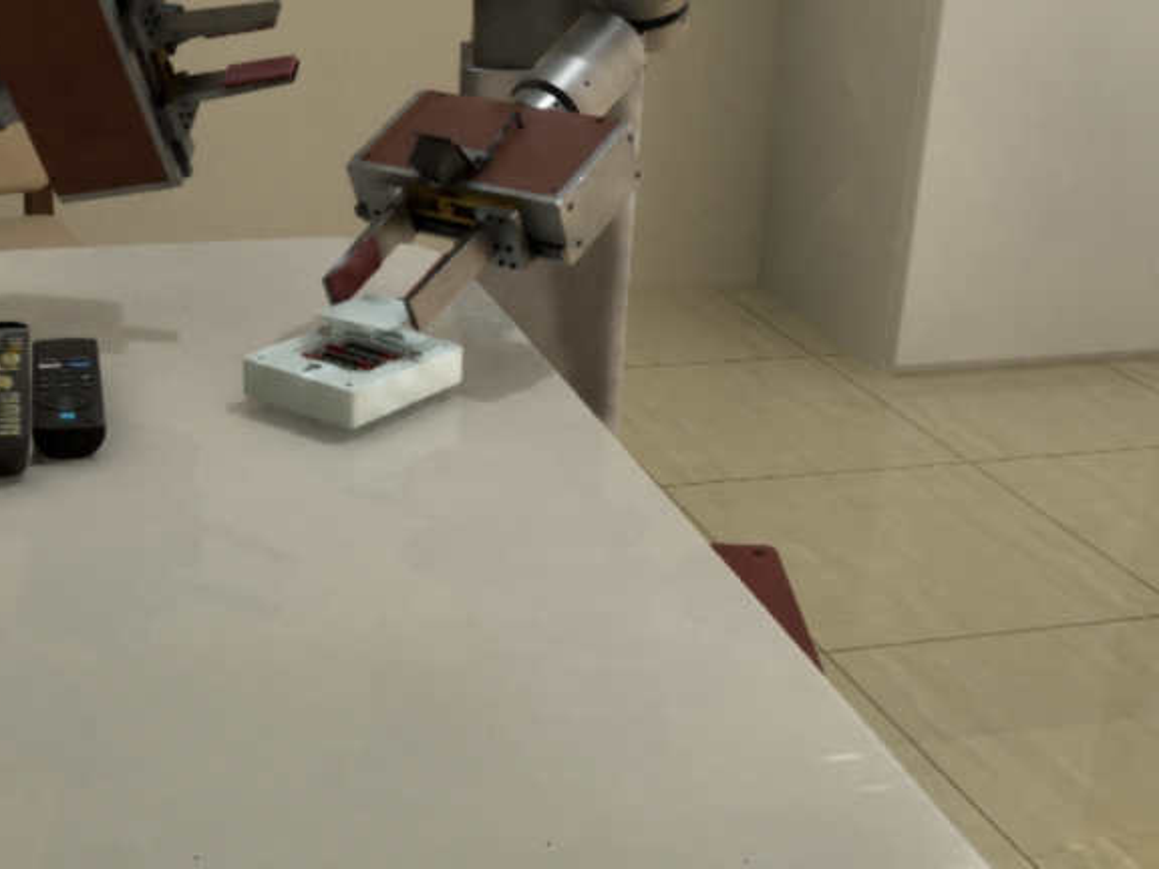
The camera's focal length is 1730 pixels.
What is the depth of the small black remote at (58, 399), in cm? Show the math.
Physical size ≈ 3.7 cm
Endpoints: (32, 399), (102, 399)
Size in the image = 102 − 32 = 70 px
Depth = focal length × physical size ÷ size in the image = 1730 × 3.7 ÷ 70 = 91.4 cm
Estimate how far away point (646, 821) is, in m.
0.603
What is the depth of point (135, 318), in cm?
110.3
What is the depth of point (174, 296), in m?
1.147
